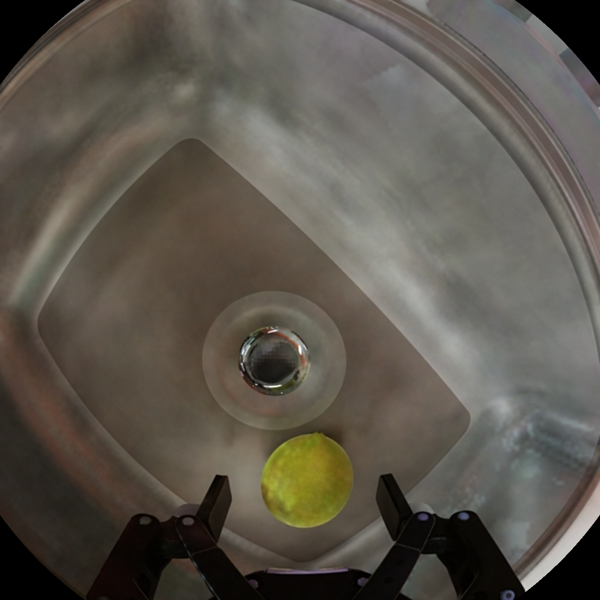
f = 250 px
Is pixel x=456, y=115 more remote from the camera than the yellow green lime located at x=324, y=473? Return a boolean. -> false
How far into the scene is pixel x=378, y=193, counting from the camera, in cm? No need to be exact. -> approximately 13cm
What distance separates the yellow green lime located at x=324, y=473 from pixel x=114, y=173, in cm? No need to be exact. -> approximately 23cm
